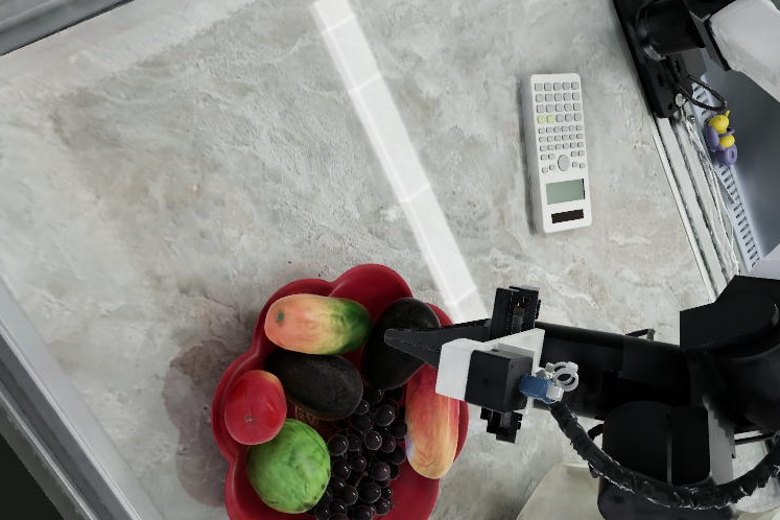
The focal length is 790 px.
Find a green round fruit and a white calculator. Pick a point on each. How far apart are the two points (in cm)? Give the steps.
Green round fruit: at (298, 466), depth: about 60.4 cm
White calculator: at (549, 207), depth: about 83.8 cm
Difference in the image plane: about 32.4 cm
Depth difference = 83.8 - 60.4 = 23.4 cm
Straight-line distance = sqrt(difference in the image plane^2 + depth difference^2) = sqrt(32.4^2 + 23.4^2) = 40.0 cm
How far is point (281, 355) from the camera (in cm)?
63.3
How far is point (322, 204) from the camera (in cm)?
69.7
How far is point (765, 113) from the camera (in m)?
1.10
